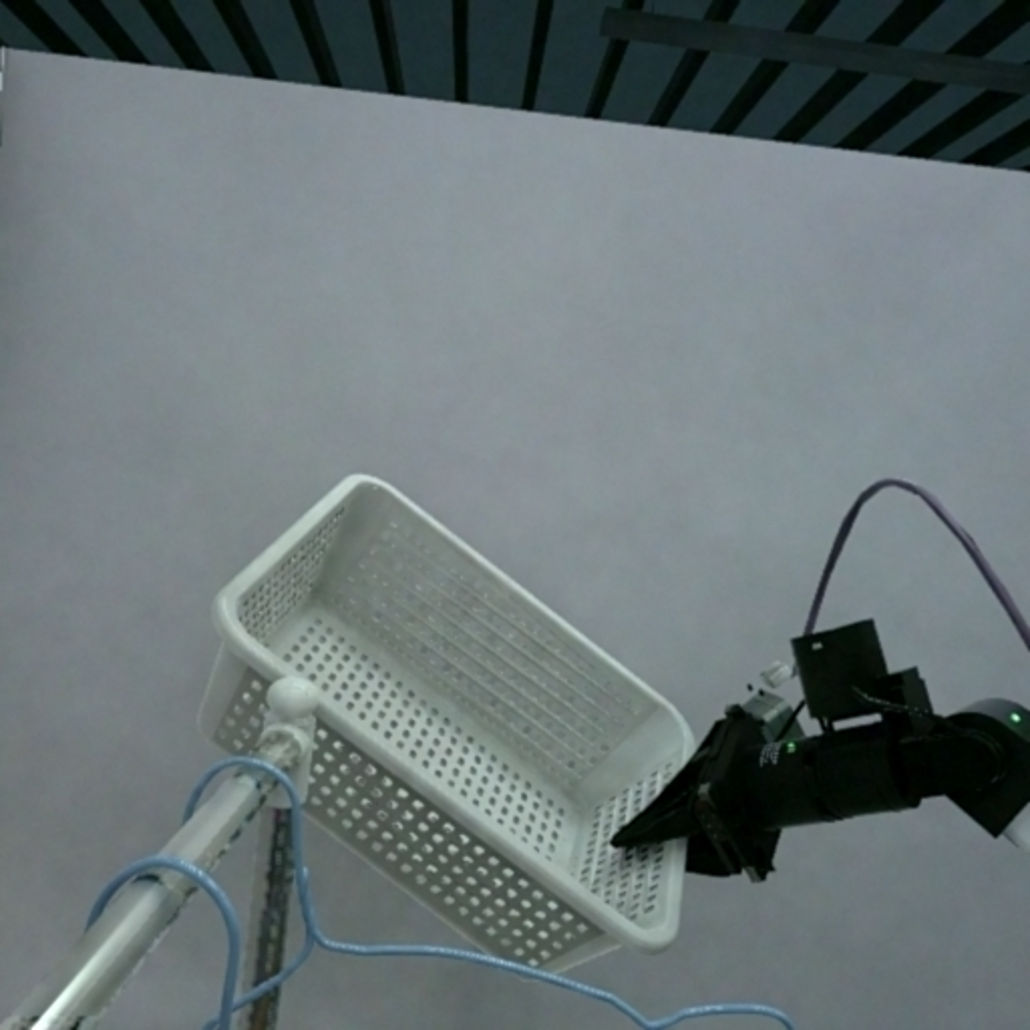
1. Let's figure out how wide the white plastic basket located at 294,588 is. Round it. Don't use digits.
thirty-five centimetres
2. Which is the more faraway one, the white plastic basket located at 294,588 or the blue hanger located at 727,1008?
the white plastic basket
